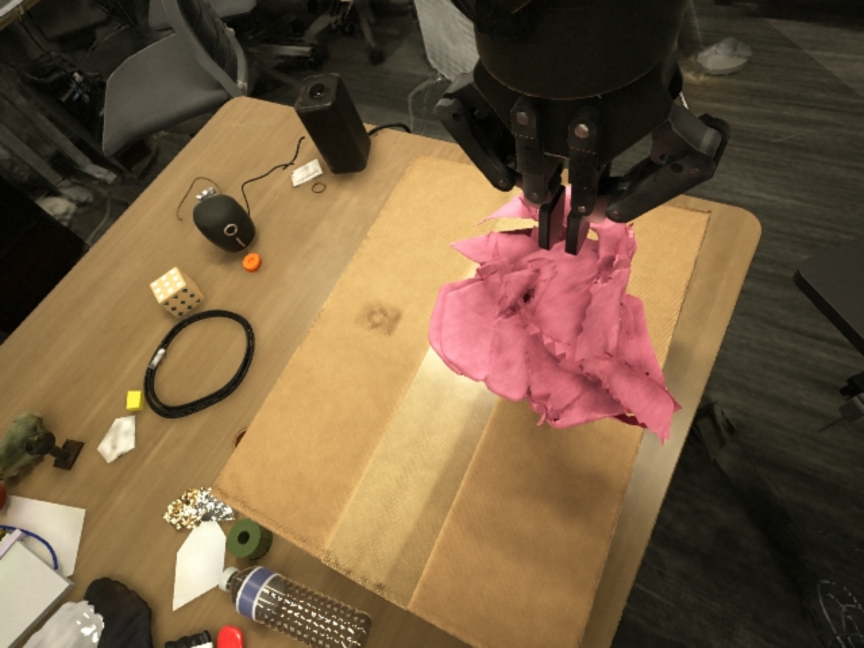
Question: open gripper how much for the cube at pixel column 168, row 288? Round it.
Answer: Approx. 7 cm.

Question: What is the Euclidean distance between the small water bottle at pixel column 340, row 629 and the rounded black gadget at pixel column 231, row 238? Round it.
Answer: Approx. 70 cm.

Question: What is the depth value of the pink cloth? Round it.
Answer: Approx. 32 cm.

